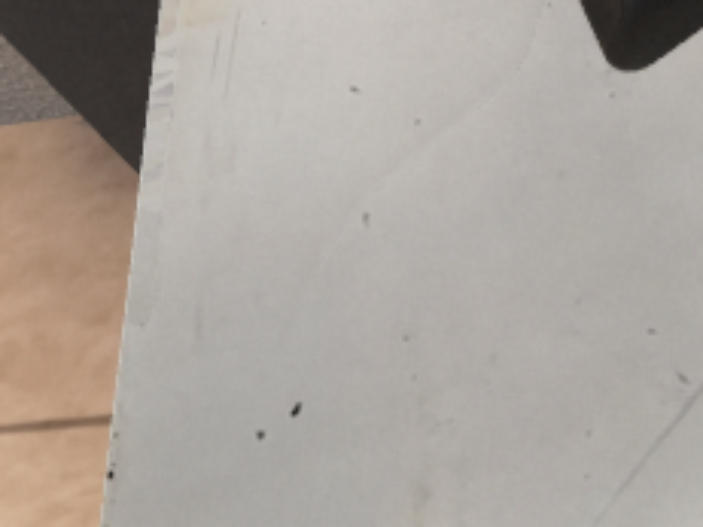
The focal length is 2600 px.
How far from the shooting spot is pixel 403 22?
59.4 cm

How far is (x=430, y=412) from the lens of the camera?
550 mm

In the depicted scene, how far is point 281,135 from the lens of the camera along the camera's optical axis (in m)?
0.594

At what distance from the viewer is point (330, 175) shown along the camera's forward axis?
58.4 centimetres

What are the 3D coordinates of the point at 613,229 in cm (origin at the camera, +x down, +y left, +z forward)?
(-0.7, -5.6, 55.2)

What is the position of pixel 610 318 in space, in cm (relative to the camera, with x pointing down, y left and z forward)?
(1.1, -5.4, 54.4)

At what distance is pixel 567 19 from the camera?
0.578 metres

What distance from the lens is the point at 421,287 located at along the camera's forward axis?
1.849 ft

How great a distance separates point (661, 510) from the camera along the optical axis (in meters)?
0.522

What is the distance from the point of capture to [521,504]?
0.534m

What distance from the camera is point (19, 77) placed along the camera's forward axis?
145.3 cm
